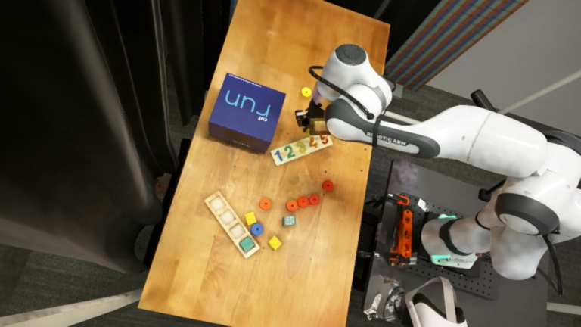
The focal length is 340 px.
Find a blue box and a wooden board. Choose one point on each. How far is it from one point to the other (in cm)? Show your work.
Blue box: at (255, 126), depth ≈ 101.0 cm
Wooden board: at (228, 213), depth ≈ 104.3 cm
Gap across the image ≈ 27.4 cm
Depth gap = 104.3 - 101.0 = 3.3 cm
Total distance = √(gap across the image² + depth gap²) = √(27.4² + 3.3²) = 27.6 cm
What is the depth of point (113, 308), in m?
0.816
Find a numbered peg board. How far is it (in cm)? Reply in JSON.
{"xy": [290, 152], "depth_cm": 113.1}
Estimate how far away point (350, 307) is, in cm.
190.7
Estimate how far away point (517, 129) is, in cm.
61.5
